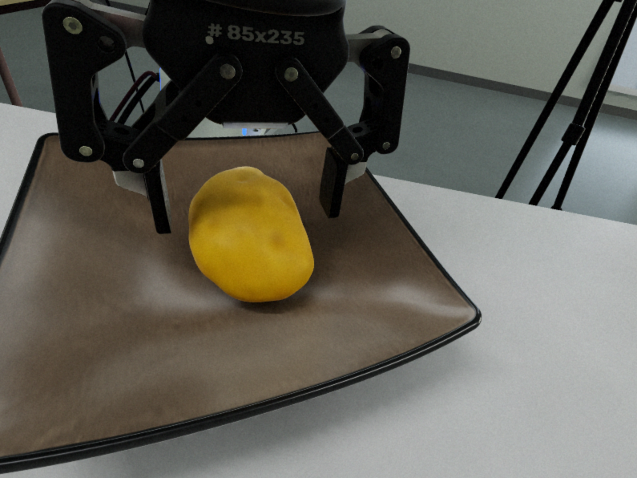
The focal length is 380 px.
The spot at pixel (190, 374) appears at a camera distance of 17 centimetres.
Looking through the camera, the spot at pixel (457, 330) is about 17 centimetres away.
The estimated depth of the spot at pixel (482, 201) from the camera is 38 centimetres.
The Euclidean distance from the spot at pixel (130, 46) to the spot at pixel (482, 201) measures 34 centimetres.
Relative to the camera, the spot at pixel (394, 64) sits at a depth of 17 centimetres.
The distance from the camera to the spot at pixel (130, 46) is 15 centimetres.
